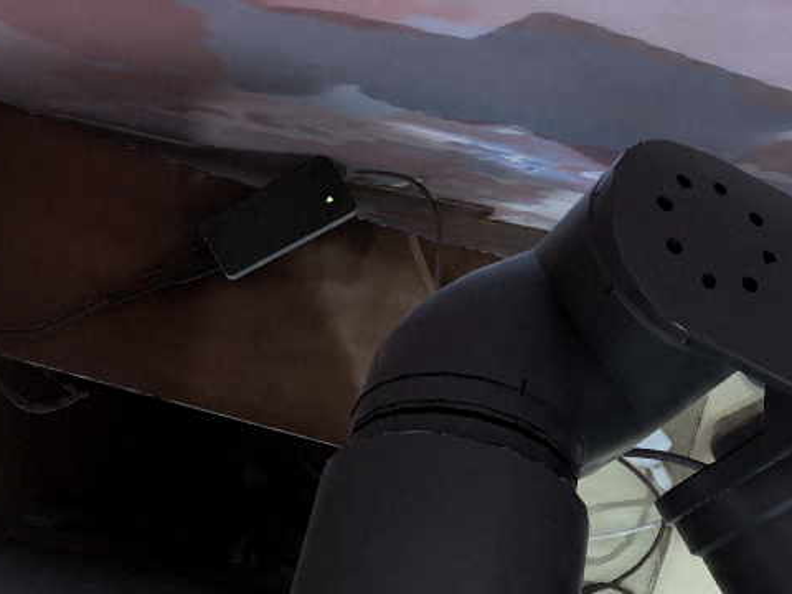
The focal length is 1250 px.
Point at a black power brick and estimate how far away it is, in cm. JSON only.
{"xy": [291, 208], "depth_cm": 78.7}
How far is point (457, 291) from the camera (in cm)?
40.6
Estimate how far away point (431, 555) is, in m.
0.337
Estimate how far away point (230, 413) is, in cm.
80.7
